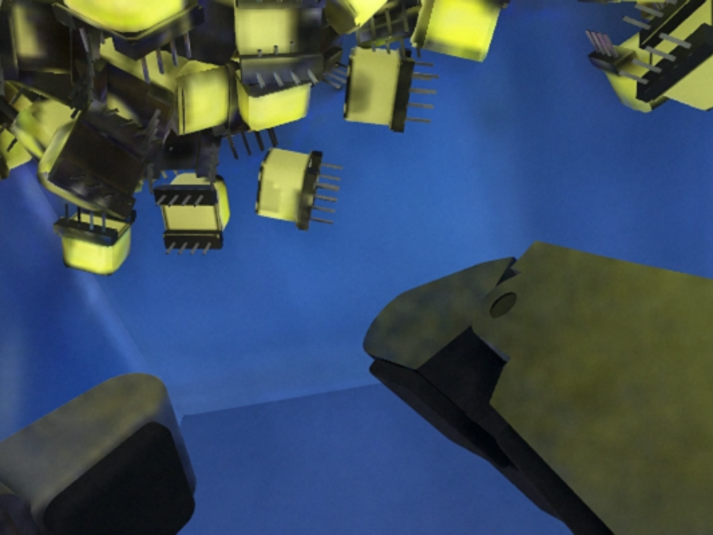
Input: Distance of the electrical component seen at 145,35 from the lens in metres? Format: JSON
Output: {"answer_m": 0.086}
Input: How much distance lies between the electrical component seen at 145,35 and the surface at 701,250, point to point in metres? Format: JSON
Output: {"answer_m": 0.168}
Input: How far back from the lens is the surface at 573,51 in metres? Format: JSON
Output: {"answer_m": 0.141}
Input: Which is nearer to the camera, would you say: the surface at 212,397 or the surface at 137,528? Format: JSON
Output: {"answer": "surface at 137,528"}
